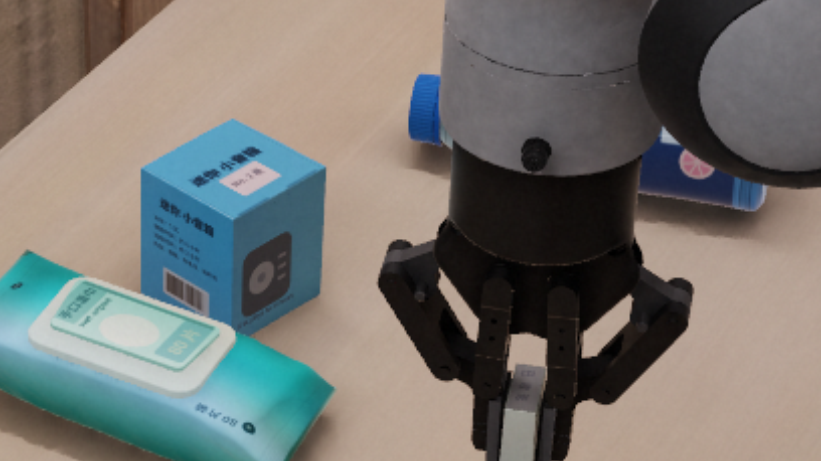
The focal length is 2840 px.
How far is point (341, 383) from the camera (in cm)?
148.3
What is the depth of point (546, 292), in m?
1.160
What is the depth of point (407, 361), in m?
1.498
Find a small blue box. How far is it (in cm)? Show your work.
Location: (254, 228)
Endpoints: (141, 227), (323, 227)
Span in pixels = 323 - 141 = 182 px
Real span ≈ 9.7 cm
Depth = focal length · real span / span in pixels = 2840 · 9.7 / 182 = 151.4 cm
